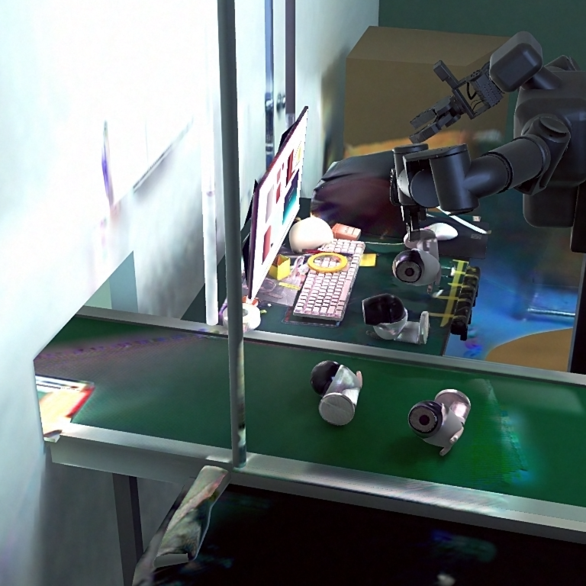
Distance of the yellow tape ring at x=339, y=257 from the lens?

Roughly 10 feet.

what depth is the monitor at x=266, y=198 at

Looks like 9 feet.

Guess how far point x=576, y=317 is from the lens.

The camera is 9 feet from point x=576, y=317.

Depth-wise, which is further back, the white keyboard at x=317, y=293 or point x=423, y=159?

That's the white keyboard at x=317, y=293.

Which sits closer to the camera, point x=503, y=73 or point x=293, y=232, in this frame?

Going with point x=503, y=73.

